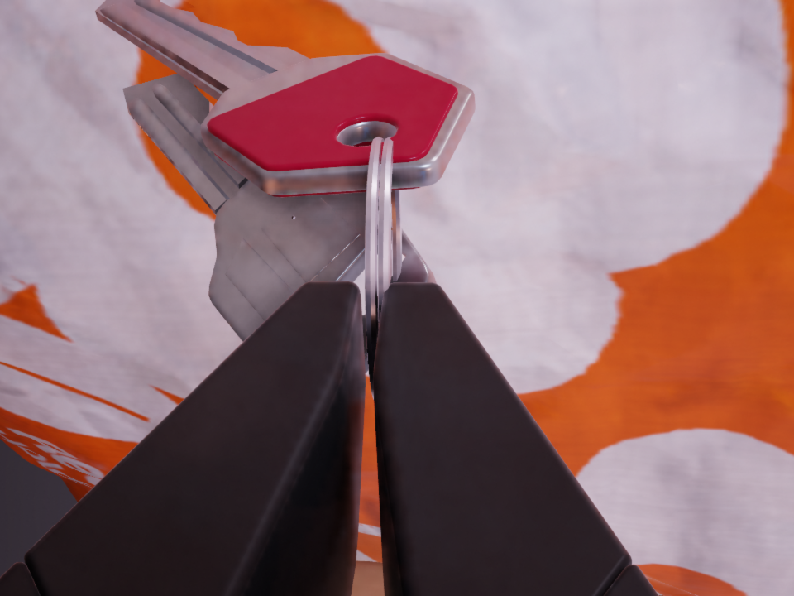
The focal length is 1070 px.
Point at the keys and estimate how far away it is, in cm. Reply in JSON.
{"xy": [321, 163], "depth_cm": 8.2}
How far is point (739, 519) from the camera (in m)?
0.26
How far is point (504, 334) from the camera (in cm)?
21.7
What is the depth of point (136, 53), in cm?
17.9
